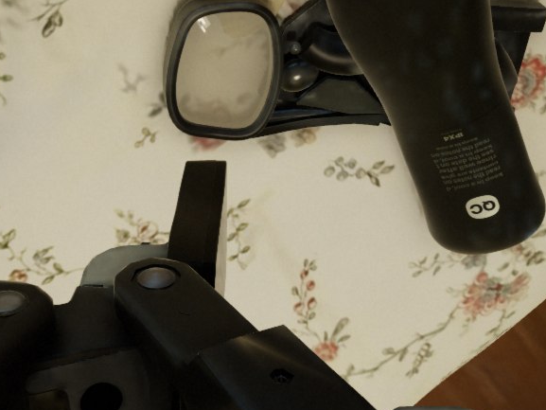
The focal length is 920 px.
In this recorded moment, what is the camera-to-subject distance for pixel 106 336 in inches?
4.55

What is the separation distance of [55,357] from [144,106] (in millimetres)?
256

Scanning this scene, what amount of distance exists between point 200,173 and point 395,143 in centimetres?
25.8

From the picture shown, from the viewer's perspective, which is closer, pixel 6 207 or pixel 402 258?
pixel 6 207

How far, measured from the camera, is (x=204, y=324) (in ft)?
0.358

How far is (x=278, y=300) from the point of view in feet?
1.405

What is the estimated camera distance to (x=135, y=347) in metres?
0.115

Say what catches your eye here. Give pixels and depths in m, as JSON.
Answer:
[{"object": "black handheld gadget", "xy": [396, 30], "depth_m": 0.294}, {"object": "black plastic gadget", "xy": [221, 37], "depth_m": 0.339}]

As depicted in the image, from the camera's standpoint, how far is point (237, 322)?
0.110 meters

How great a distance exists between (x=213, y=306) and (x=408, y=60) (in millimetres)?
208

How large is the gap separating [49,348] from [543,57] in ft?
1.071

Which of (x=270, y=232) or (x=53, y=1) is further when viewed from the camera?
(x=270, y=232)

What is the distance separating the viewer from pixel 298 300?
0.432m

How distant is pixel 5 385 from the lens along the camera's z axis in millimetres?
103

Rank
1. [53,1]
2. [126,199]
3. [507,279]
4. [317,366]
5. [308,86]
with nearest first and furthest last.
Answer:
[317,366] < [53,1] < [308,86] < [126,199] < [507,279]

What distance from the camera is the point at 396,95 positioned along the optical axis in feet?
1.068

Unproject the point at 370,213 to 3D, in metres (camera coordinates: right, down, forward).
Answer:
(0.044, 0.004, 0.418)

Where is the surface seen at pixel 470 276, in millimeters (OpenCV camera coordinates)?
(98, 35, 457)
